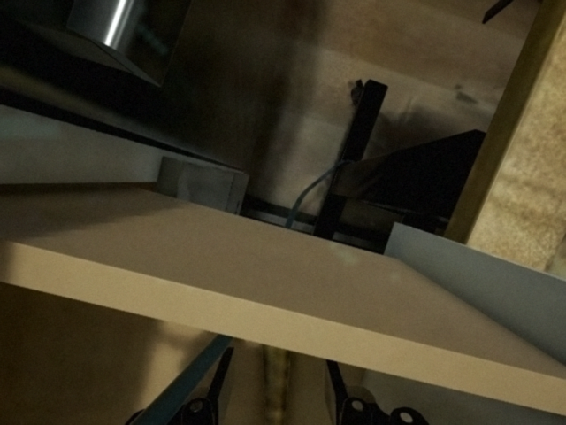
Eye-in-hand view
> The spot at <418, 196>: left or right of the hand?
Pretty sure it's right.
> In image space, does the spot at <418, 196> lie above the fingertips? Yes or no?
Yes.
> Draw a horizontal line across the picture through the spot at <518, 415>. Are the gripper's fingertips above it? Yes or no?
Yes.
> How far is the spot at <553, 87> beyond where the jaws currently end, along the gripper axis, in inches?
The spot at <553, 87> is 1.2 in ahead.
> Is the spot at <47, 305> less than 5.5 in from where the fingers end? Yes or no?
No
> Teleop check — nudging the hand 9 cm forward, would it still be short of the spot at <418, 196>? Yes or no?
Yes
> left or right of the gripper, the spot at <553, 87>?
The spot at <553, 87>? right.
